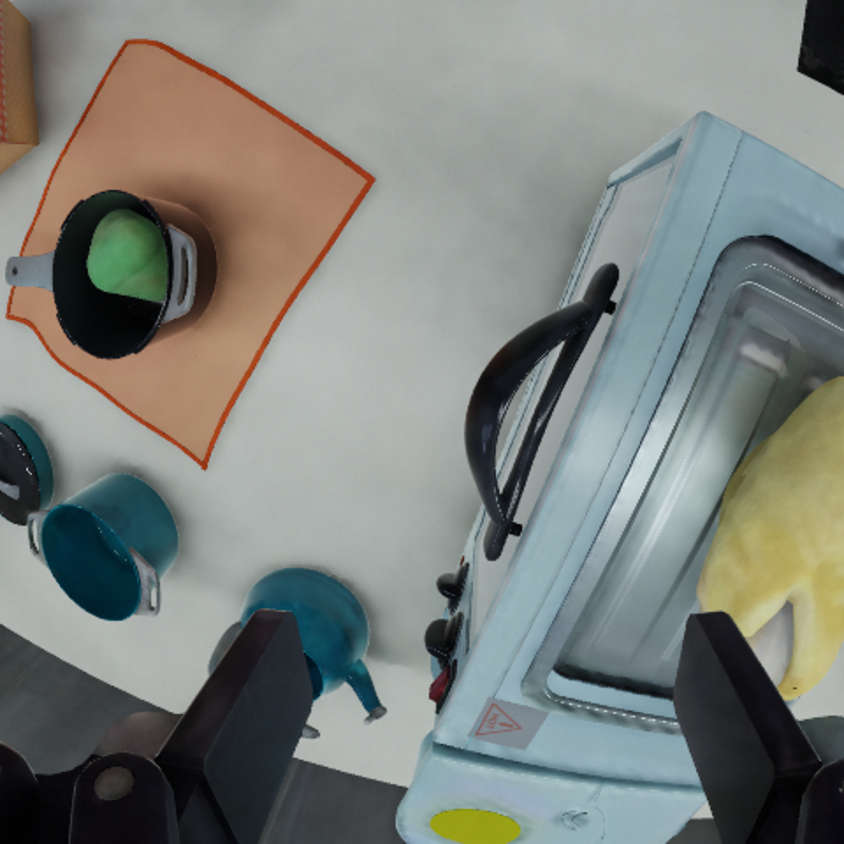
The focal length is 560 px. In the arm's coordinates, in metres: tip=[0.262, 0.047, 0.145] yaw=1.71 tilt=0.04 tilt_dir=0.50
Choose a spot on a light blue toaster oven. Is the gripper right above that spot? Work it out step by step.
Light blue toaster oven: pixel (494, 783)
Where the gripper would land: (493, 425)
Offset right in the picture ≈ -0.001 m
Offset up in the picture ≈ -0.200 m
Picture right, in the arm's axes = (cos(yaw), sin(yaw)) = (cos(1.71), sin(1.71)) = (-0.139, 0.990)
Picture up, in the arm's axes = (-sin(yaw), cos(yaw)) = (-0.990, -0.139)
Move = offset right * picture right + offset up * picture up = -0.001 * (-0.139, 0.990) + (-0.200) * (-0.990, -0.139) = (0.198, 0.027) m
Goal = tip + move = (0.262, 0.047) + (0.198, 0.027) = (0.460, 0.074) m
Distance to move = sqrt(0.198^2 + 0.027^2) = 0.200 m
Lined up (within 0.02 m)? 0.200 >= 0.02, so no
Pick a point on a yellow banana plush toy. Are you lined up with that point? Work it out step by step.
Yellow banana plush toy: pixel (818, 549)
Where the gripper would land: (493, 425)
Offset right in the picture ≈ 0.110 m
Offset up in the picture ≈ -0.024 m
Picture right, in the arm's axes = (cos(yaw), sin(yaw)) = (cos(1.71), sin(1.71)) = (-0.139, 0.990)
Picture up, in the arm's axes = (-sin(yaw), cos(yaw)) = (-0.990, -0.139)
Move = offset right * picture right + offset up * picture up = 0.110 * (-0.139, 0.990) + (-0.024) * (-0.990, -0.139) = (0.008, 0.112) m
Goal = tip + move = (0.262, 0.047) + (0.008, 0.112) = (0.270, 0.159) m
Distance to move = sqrt(0.008^2 + 0.112^2) = 0.112 m
Lined up (within 0.02 m)? 0.112 >= 0.02, so no
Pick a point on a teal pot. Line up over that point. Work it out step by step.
Teal pot: pixel (132, 537)
Where the gripper would land: (493, 425)
Offset right in the picture ≈ -0.291 m
Offset up in the picture ≈ -0.133 m
Picture right, in the arm's axes = (cos(yaw), sin(yaw)) = (cos(1.71), sin(1.71)) = (-0.139, 0.990)
Picture up, in the arm's axes = (-sin(yaw), cos(yaw)) = (-0.990, -0.139)
Move = offset right * picture right + offset up * picture up = -0.291 * (-0.139, 0.990) + (-0.133) * (-0.990, -0.139) = (0.172, -0.270) m
Goal = tip + move = (0.262, 0.047) + (0.172, -0.270) = (0.434, -0.223) m
Distance to move = sqrt(0.172^2 + (-0.270)^2) = 0.320 m
Lined up before the move (within 0.02 m)? 0.320 >= 0.02, so no
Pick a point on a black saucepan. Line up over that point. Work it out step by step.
Black saucepan: pixel (72, 289)
Where the gripper would land: (493, 425)
Offset right in the picture ≈ -0.314 m
Offset up in the picture ≈ 0.065 m
Picture right, in the arm's axes = (cos(yaw), sin(yaw)) = (cos(1.71), sin(1.71)) = (-0.139, 0.990)
Picture up, in the arm's axes = (-sin(yaw), cos(yaw)) = (-0.990, -0.139)
Move = offset right * picture right + offset up * picture up = -0.314 * (-0.139, 0.990) + 0.065 * (-0.990, -0.139) = (-0.021, -0.320) m
Goal = tip + move = (0.262, 0.047) + (-0.021, -0.320) = (0.241, -0.273) m
Distance to move = sqrt((-0.021)^2 + (-0.320)^2) = 0.321 m
Lined up before the move (within 0.02 m)? 0.321 >= 0.02, so no
